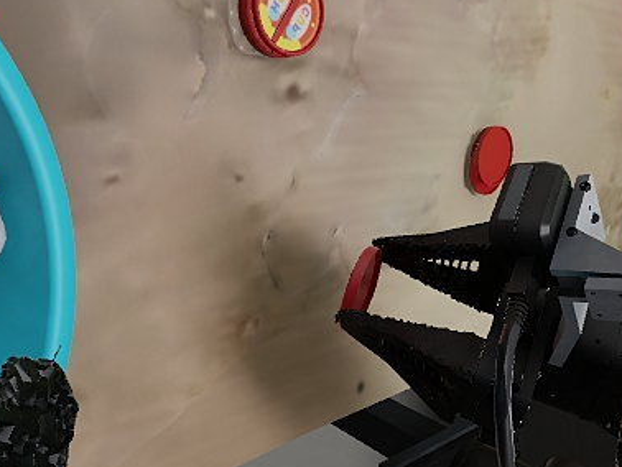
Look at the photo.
Depth to the red lid at (366,277), please. (Unit: centimetres) A rough figure will do. Say it as you would aloud.

Thirty-four centimetres

Out of the point at (459,446) and the point at (33,451), which one is the farther away?

The point at (459,446)

What's the depth to the point at (389,441) (centimetres)? A rough figure will do. Say it as you would aloud.

Sixty-two centimetres

At what distance from the camera does the point at (41,421) appear (centimetres)? A rough figure will do. Say it as you would aloud.

Nine centimetres

What depth would a depth sensor at the camera report for the point at (295,41) (centimetres)? A rough figure will do. Say it as you would aloud.

Thirty-six centimetres

depth check: the point at (489,356) vs the point at (280,20), which is farther

The point at (280,20)

